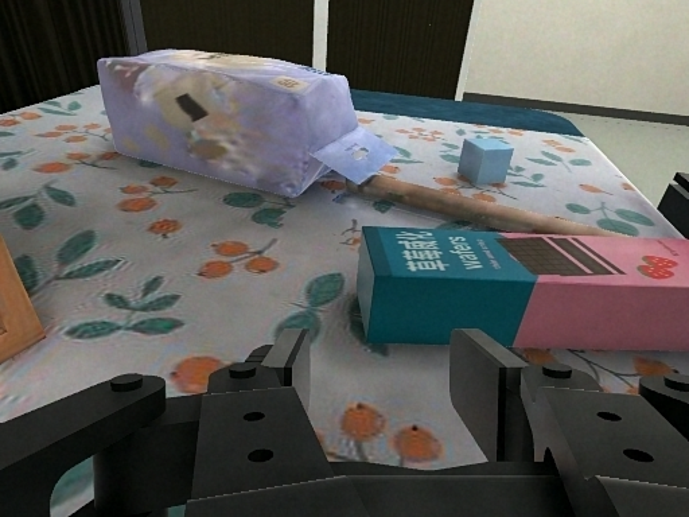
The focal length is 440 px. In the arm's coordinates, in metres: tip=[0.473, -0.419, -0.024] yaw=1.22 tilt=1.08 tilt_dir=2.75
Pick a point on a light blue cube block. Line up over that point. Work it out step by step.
Light blue cube block: pixel (483, 156)
Going straight down, the gripper lands at: (359, 509)
Gap right in the image ≈ 0.127 m
Gap up in the image ≈ 0.319 m
Image right, in the arm's axes = (cos(yaw), sin(yaw)) = (cos(1.22), sin(1.22)) = (0.344, 0.939)
Image up, in the arm's axes = (-sin(yaw), cos(yaw)) = (-0.939, 0.344)
Move = gap right × image right + gap up × image up = 0.127 × (0.344, 0.939) + 0.319 × (-0.939, 0.344) = (-0.256, 0.229) m
Target = tip + move = (0.473, -0.419) + (-0.256, 0.229) = (0.217, -0.190) m
Distance to move = √((-0.256)² + 0.229²) = 0.343 m
Already lined up (within 0.02 m)? 0.343 ≥ 0.02, so no
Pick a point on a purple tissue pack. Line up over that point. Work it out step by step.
Purple tissue pack: pixel (199, 116)
Going straight down, the gripper lands at: (359, 509)
Gap right in the image ≈ -0.132 m
Gap up in the image ≈ 0.294 m
Image right, in the arm's axes = (cos(yaw), sin(yaw)) = (cos(1.22), sin(1.22)) = (0.344, 0.939)
Image up, in the arm's axes = (-sin(yaw), cos(yaw)) = (-0.939, 0.344)
Move = gap right × image right + gap up × image up = -0.132 × (0.344, 0.939) + 0.294 × (-0.939, 0.344) = (-0.321, -0.023) m
Target = tip + move = (0.473, -0.419) + (-0.321, -0.023) = (0.152, -0.442) m
Distance to move = √((-0.321)² + (-0.023)²) = 0.322 m
Already lined up (within 0.02 m)? 0.322 ≥ 0.02, so no
